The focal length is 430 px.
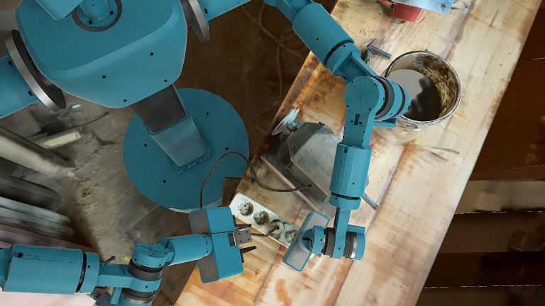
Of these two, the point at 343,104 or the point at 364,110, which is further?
the point at 343,104

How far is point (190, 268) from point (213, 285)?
993 millimetres

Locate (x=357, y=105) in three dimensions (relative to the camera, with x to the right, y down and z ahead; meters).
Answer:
(0.160, -0.089, 0.806)

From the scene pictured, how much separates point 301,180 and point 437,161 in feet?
1.38

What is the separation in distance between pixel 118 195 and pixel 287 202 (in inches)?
48.66

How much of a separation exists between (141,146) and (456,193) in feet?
4.28

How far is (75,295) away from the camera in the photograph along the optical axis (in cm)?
177.2

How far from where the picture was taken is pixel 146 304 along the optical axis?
0.71m

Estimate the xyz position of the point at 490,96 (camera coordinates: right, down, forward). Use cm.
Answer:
(66.0, -17.1, 129.4)

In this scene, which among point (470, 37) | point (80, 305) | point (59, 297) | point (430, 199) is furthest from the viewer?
point (80, 305)

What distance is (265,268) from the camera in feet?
3.79

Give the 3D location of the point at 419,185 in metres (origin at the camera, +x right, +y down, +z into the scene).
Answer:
(0.422, 0.094, 1.225)

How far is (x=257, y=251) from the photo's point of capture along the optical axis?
1.16 m

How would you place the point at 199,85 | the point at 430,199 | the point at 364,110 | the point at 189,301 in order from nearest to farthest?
the point at 364,110, the point at 189,301, the point at 430,199, the point at 199,85

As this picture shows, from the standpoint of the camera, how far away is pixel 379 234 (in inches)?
46.85

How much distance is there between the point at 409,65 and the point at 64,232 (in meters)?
1.70

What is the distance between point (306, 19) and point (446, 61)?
0.41 m

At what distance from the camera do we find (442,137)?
125.9 cm

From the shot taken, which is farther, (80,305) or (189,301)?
(80,305)

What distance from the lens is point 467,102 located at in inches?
50.63

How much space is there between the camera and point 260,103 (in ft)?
7.46

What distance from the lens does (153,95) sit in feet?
3.59

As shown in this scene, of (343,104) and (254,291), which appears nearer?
(254,291)
